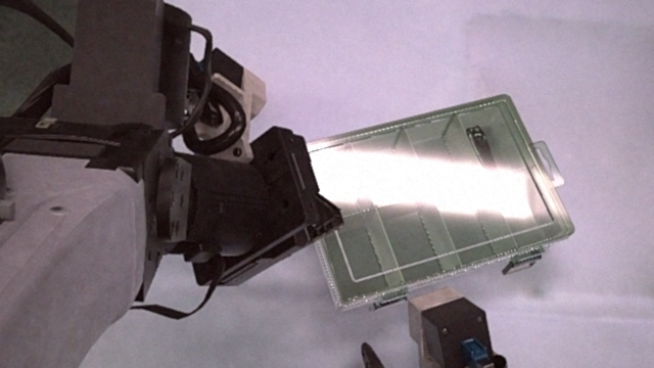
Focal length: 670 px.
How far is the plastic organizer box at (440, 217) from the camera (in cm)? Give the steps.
Real size ≈ 13.5 cm
Edge pixels: (414, 115), (455, 276)
Apparent size = sqrt((455 - 414)^2 + (276 - 115)^2) = 166 px
Depth = focal length * real size / apparent size = 670 * 13.5 / 166 = 54.5 cm
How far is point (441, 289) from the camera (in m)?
0.41
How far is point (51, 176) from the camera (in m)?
0.21
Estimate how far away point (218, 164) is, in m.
0.38
